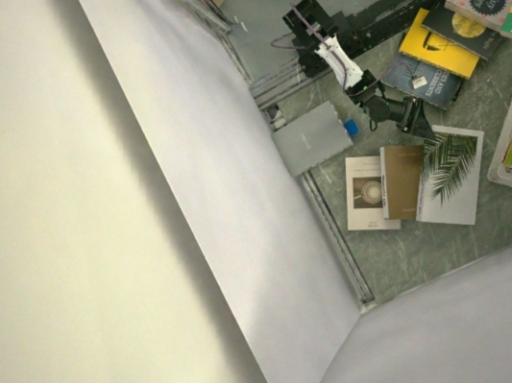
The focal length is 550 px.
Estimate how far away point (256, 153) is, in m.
1.506
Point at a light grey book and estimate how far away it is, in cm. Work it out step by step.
Pixel: (300, 139)
Opposite edges: (280, 156), (341, 121)
Size in pixels = √((341 - 280)² + (156 - 121)²) = 70 px
True size ≈ 22.3 cm
Distance = focal length × true size / size in pixels = 550 × 22.3 / 70 = 175.2 cm
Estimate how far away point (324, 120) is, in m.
1.682
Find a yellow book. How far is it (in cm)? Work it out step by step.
Pixel: (444, 59)
Opposite edges: (410, 29), (477, 60)
Size in pixels = √((477 - 410)² + (60 - 29)²) = 74 px
True size ≈ 21.3 cm
Distance = focal length × true size / size in pixels = 550 × 21.3 / 74 = 158.3 cm
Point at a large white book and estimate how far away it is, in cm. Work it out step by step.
Pixel: (451, 168)
Opposite edges: (445, 222), (454, 127)
Size in pixels = √((454 - 445)² + (222 - 127)²) = 95 px
True size ≈ 26.7 cm
Distance = focal length × true size / size in pixels = 550 × 26.7 / 95 = 154.6 cm
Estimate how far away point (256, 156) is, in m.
1.478
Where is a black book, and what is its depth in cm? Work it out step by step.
Pixel: (469, 39)
Opposite edges: (429, 10), (493, 50)
Size in pixels = √((493 - 429)² + (50 - 10)²) = 75 px
True size ≈ 21.6 cm
Distance = focal length × true size / size in pixels = 550 × 21.6 / 75 = 158.4 cm
